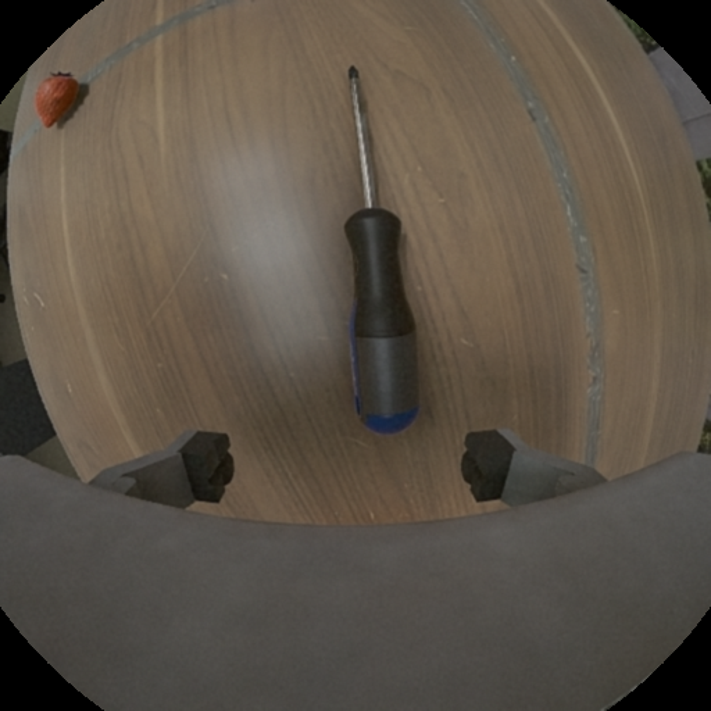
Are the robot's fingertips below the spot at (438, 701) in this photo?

no

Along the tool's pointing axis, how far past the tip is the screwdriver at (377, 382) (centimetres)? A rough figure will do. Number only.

5

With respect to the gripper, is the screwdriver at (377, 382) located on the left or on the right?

right

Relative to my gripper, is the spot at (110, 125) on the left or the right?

left

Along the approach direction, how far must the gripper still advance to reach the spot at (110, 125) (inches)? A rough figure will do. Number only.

3

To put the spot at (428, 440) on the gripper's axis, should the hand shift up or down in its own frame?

down

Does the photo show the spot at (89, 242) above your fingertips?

yes

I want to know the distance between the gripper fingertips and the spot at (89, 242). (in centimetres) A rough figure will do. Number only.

22

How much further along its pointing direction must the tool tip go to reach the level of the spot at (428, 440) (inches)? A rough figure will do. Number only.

3

